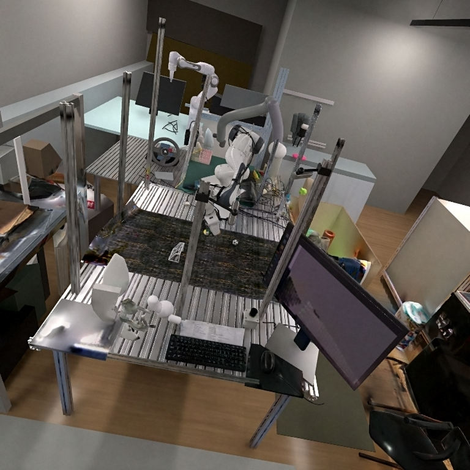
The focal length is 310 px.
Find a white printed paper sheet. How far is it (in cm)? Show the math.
Pixel: (191, 325)
Opposite edges: (180, 327), (243, 337)
Size in the image = sqrt((243 - 180)**2 + (337 - 327)**2) = 64 px
True size ~ 29.7 cm
Distance from the camera = focal length * true size / size in the image = 310 * 29.7 / 64 = 143.9 cm
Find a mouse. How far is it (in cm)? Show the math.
Pixel: (268, 365)
Opposite edges: (267, 350), (267, 373)
Size in the image = 373 - 350 = 23 px
True size ~ 9.8 cm
Distance from the camera = focal length * true size / size in the image = 310 * 9.8 / 23 = 132.1 cm
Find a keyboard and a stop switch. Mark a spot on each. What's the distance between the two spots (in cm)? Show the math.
Keyboard: pixel (193, 352), depth ~ 131.5 cm
Stop switch: pixel (253, 320), depth ~ 148.8 cm
Gap in the image plane ~ 28.1 cm
Depth gap = 148.8 - 131.5 = 17.3 cm
Distance = sqrt(gap in the image plane**2 + depth gap**2) = sqrt(28.1**2 + 17.3**2) = 33.0 cm
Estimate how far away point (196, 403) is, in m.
1.89
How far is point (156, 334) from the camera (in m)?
1.37
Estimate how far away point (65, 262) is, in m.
2.23
